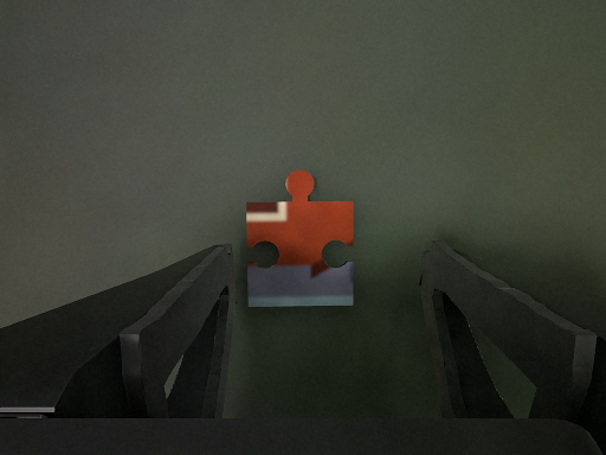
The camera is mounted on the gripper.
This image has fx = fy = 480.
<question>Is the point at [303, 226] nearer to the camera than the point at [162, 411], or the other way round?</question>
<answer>point at [162, 411]</answer>
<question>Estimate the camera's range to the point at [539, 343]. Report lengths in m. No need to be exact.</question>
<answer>0.07</answer>
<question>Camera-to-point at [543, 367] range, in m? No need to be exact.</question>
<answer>0.07</answer>
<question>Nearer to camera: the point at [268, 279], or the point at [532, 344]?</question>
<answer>point at [532, 344]</answer>
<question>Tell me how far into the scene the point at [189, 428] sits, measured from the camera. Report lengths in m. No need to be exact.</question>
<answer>0.04</answer>
